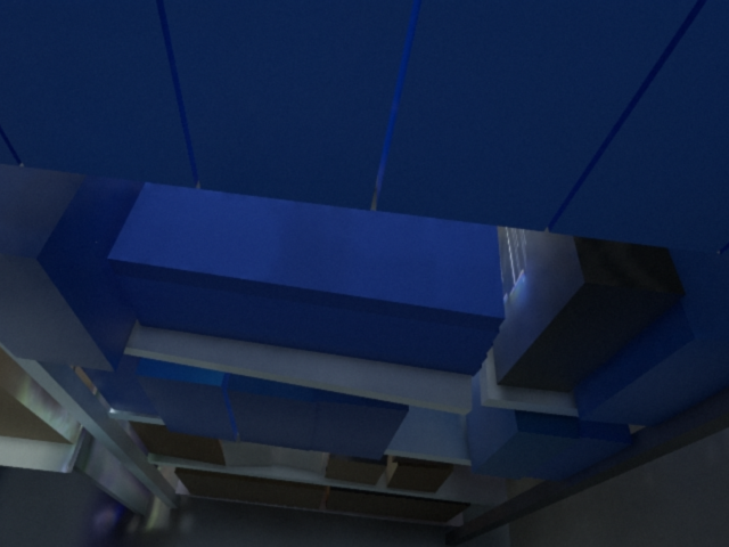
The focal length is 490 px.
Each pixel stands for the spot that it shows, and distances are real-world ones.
<question>how far away is point 629,79 from point 398,336</question>
<answer>40.7 centimeters</answer>
<question>For point 719,65 and point 297,390, which is farther from the camera?</question>
<answer>Point 297,390</answer>
<question>camera to point 629,79 longer than camera to point 71,457? Reply YES or NO.</question>
<answer>NO</answer>
<question>Report the depth value at point 398,336.</question>
<answer>63.3 centimeters</answer>
